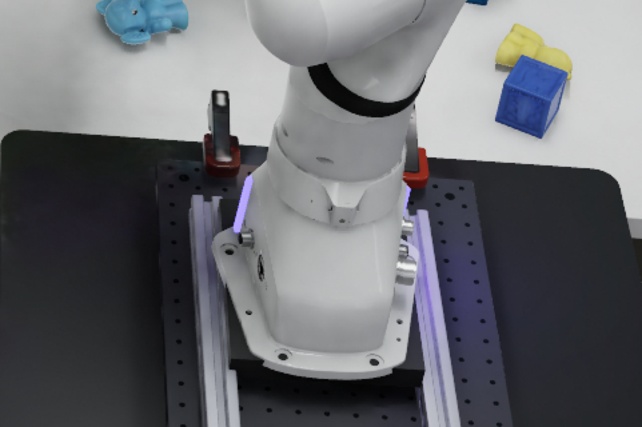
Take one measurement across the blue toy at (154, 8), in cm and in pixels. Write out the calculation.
Real size ~ 8.7 cm
Edge pixels: (106, 23), (182, 0)
Size in the image = sqrt((182 - 106)**2 + (23 - 0)**2) = 79 px
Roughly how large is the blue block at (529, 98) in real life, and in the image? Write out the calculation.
Real size ~ 7.6 cm
Edge pixels: (518, 130), (544, 62)
Size in the image = sqrt((544 - 518)**2 + (130 - 62)**2) = 73 px
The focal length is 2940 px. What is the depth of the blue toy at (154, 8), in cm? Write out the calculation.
Distance = focal length * real size / size in the image = 2940 * 8.7 / 79 = 323.8 cm
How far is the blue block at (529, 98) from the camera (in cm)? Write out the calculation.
Distance = focal length * real size / size in the image = 2940 * 7.6 / 73 = 306.1 cm
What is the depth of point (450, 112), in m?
3.070
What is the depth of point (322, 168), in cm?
251.3
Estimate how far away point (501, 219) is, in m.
2.790
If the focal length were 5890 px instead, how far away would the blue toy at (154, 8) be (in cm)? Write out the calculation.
Distance = focal length * real size / size in the image = 5890 * 8.7 / 79 = 648.6 cm
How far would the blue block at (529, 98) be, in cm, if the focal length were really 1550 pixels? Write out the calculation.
Distance = focal length * real size / size in the image = 1550 * 7.6 / 73 = 161.4 cm
